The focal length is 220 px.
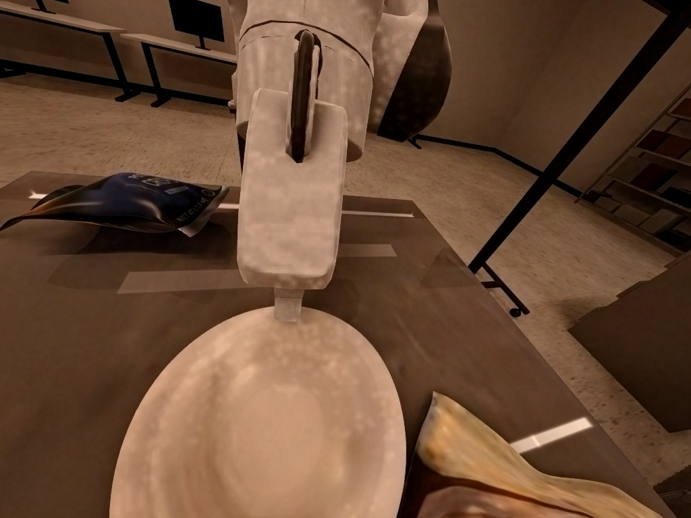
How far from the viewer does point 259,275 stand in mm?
79

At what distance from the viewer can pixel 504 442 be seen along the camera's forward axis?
0.561ft

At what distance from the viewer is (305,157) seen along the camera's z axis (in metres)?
0.076

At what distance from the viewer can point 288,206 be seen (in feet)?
0.250

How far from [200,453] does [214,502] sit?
0.084 ft

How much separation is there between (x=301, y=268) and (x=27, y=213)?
285 millimetres

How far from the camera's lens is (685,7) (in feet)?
2.187

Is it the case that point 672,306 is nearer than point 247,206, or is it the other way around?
point 247,206

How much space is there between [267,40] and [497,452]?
11.72 inches

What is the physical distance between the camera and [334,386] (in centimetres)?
17.9

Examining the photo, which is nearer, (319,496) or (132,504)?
(132,504)

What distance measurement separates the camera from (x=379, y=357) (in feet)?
0.553

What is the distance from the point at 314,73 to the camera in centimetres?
6.6

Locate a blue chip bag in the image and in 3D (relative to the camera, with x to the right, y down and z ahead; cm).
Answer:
(197, 203), at (-16.8, -6.3, 25.4)

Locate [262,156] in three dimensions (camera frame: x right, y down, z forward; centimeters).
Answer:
(-2.7, -3.4, 7.4)

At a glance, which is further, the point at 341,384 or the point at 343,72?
the point at 341,384

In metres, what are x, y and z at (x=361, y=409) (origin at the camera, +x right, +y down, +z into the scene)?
(0.011, 0.105, 0.156)

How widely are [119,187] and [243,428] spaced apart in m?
0.237
